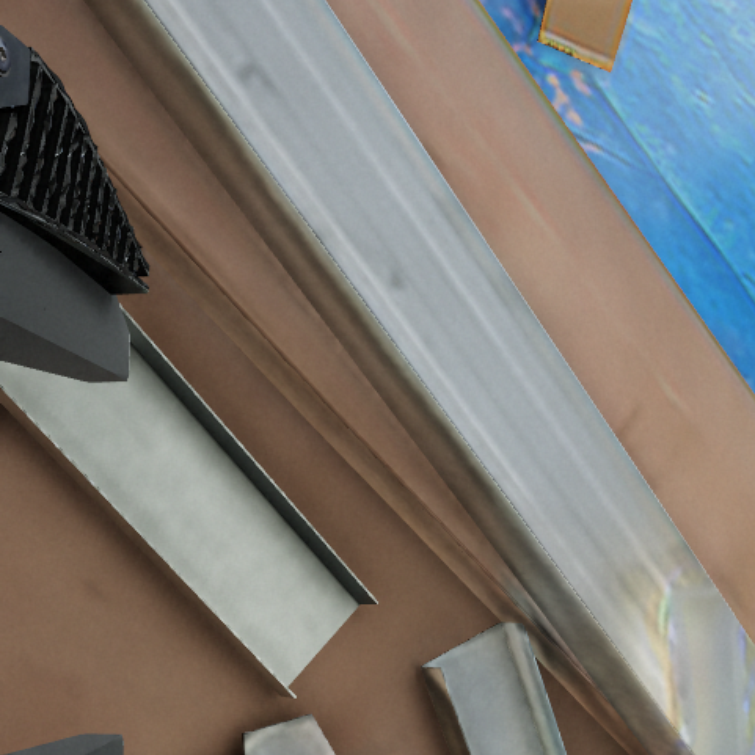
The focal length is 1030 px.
What is the lateral distance, with direction, from the gripper tips to the long silver metal channel at (474, 424)? [cm]
5.2 cm to the right

What is the lateral distance, with direction, from the gripper tips to the bent metal channel offcut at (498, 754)? [cm]
5.4 cm to the right

What is the lateral distance, with direction, from the gripper tips to point (397, 225)? [cm]
3.3 cm to the right

From this vantage point, how far off is the bent metal channel offcut? [cm]
About 32.8 cm

Along the approach axis only, how far from the fingertips to point (200, 611)? [cm]
About 7.7 cm

I want to know how far the long silver metal channel at (474, 424) is from the camera. [cm]
About 28.7 cm

What vertical offset, in the gripper frame, lies between point (200, 611) and the gripper's approach axis? [cm]
1.5 cm down

